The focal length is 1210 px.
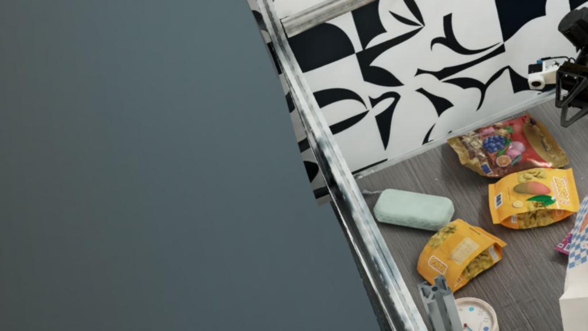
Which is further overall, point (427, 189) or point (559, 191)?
point (427, 189)

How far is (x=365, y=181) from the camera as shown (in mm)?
2756

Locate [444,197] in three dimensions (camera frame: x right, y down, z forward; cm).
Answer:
(32.3, 6.9, 260.6)

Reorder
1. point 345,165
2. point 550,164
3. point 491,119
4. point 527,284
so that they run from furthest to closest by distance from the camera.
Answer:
point 491,119 → point 550,164 → point 527,284 → point 345,165

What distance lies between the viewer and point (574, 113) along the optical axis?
2722 millimetres

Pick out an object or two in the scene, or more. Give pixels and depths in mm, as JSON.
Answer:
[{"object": "yellow-orange snack bag", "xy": [557, 188], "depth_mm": 2517}, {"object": "pale green case", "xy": [400, 203], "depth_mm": 2628}]

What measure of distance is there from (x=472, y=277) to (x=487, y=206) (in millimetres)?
194

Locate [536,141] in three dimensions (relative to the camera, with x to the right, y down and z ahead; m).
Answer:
(0.532, -0.054, 2.664)

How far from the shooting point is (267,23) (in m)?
2.475

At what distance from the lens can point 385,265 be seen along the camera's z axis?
203.0 cm

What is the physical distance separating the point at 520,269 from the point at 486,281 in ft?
0.239

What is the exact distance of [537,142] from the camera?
8.733 feet

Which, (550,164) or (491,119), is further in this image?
(491,119)

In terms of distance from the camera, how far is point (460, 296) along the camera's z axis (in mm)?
2455

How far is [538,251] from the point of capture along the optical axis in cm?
248.0

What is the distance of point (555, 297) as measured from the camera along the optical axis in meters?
2.389

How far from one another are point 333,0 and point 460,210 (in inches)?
20.86

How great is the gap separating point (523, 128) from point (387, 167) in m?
0.316
